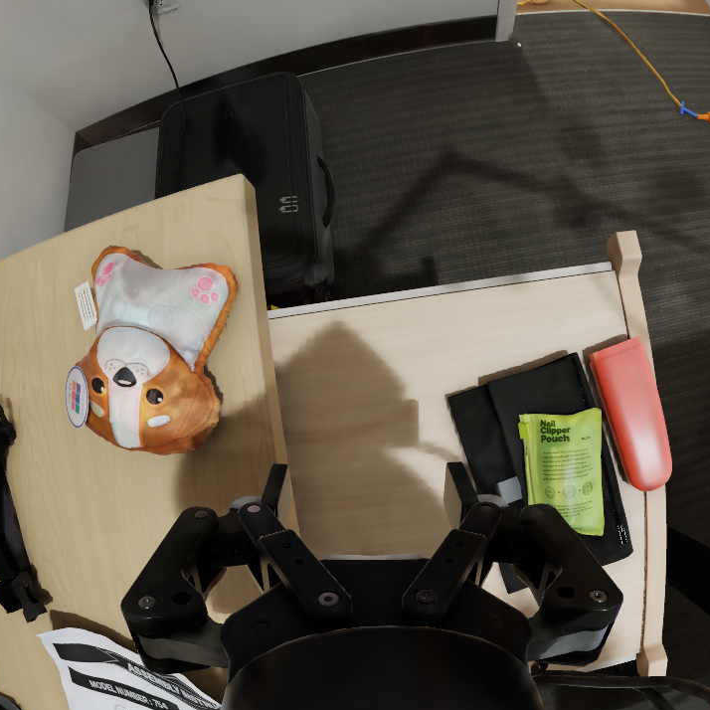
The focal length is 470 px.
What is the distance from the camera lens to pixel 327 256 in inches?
39.46

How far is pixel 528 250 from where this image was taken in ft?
3.319

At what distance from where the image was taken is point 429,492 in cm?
33.9

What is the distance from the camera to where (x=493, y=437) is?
1.076ft

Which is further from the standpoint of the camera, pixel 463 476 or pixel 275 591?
pixel 463 476

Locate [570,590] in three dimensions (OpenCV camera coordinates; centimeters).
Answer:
(6.2, 6.9, 11.3)

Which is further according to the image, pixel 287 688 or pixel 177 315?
pixel 177 315

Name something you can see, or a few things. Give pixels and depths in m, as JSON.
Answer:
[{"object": "green packet", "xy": [576, 459], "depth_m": 0.291}, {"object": "orange plush puppy", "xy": [138, 391], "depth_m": 0.243}, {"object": "black pouch", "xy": [501, 460], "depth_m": 0.327}]

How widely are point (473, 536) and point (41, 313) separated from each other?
0.369 m

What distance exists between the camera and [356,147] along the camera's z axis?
43.36 inches

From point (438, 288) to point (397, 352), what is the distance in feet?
0.192

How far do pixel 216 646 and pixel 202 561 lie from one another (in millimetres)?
51

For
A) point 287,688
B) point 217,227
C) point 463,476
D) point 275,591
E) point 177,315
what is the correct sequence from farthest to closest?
point 217,227 → point 177,315 → point 463,476 → point 275,591 → point 287,688

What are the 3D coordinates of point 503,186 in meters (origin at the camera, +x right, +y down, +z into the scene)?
(0.360, -0.403, 1.032)

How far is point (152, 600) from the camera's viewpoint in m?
0.108

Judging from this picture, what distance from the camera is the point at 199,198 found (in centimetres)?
31.1

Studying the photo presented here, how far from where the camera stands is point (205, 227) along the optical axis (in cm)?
30.8

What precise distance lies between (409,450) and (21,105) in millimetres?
1321
